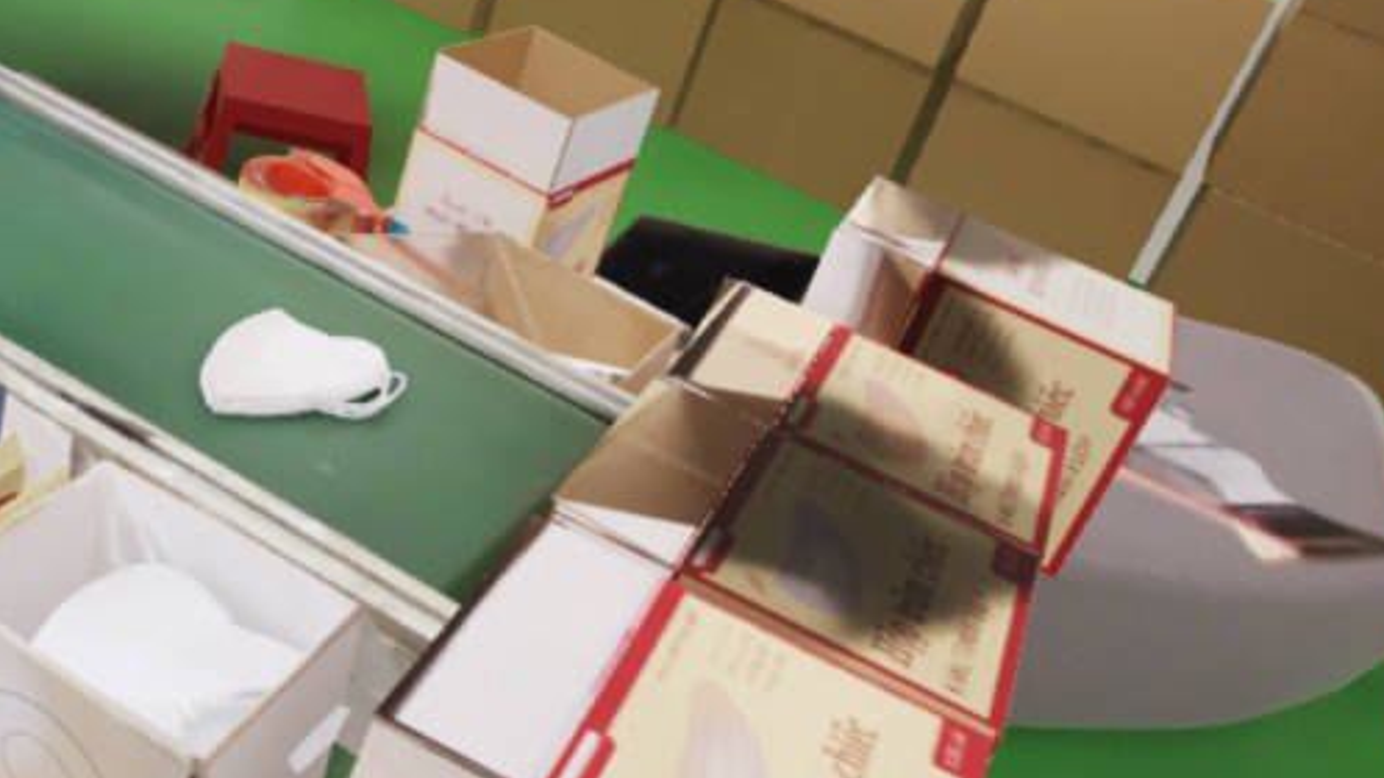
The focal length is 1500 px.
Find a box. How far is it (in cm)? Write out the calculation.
Position in the image: (929, 629)
Edge pixels: (603, 436), (1019, 659)
Size in the image = √((1019 - 603)² + (659 - 436)²) = 472 px
True size ≈ 28.6 cm
Distance from the camera = focal length · true size / size in the image = 1500 · 28.6 / 472 = 90.9 cm
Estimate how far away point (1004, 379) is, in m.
1.231
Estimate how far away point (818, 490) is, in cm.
99.2
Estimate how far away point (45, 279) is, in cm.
112.0
